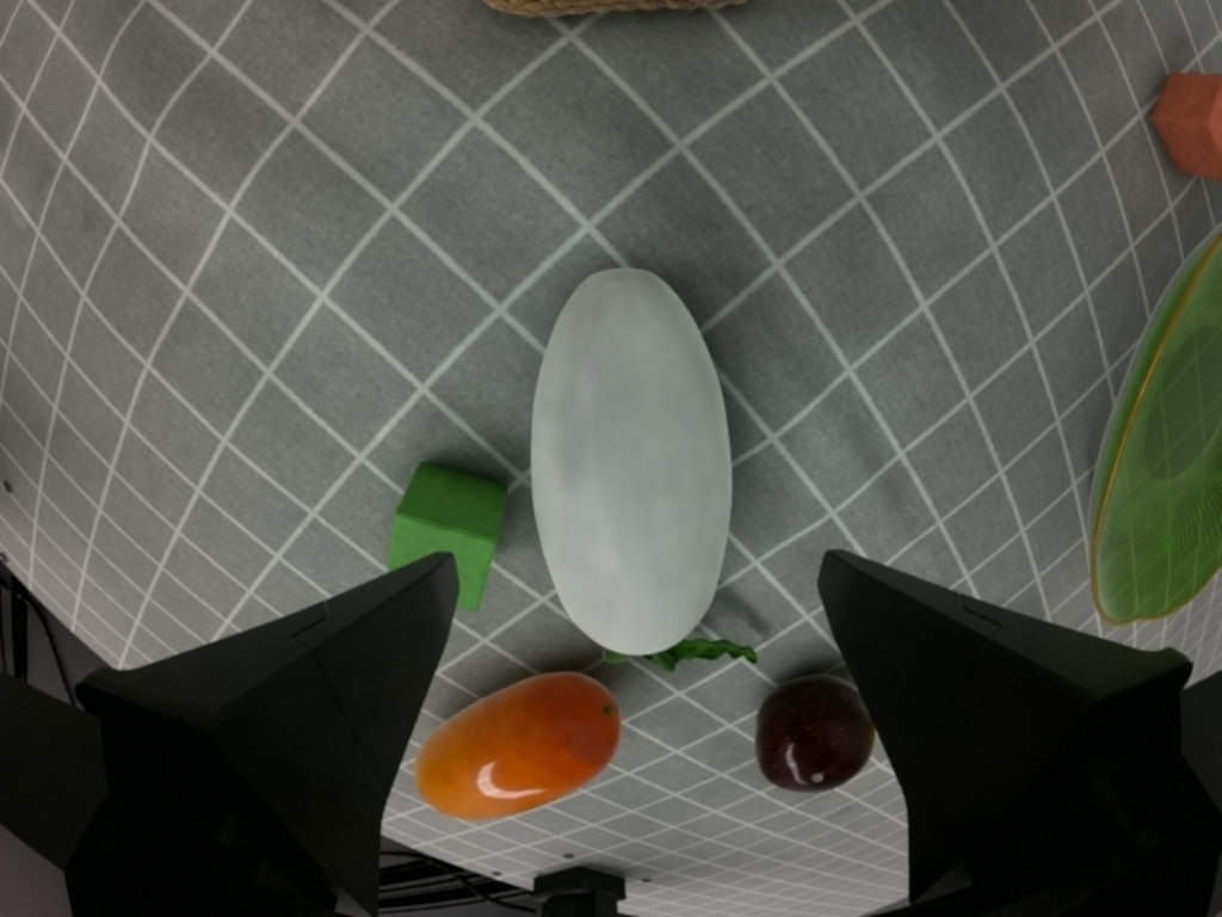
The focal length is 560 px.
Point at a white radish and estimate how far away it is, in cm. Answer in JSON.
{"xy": [637, 355], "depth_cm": 12.6}
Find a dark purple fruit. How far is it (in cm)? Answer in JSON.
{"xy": [822, 740], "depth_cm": 21.6}
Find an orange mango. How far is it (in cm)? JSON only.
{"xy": [510, 770], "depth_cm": 20.1}
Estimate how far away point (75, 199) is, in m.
0.132
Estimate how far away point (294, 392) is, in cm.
17.9
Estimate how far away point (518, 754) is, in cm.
20.1
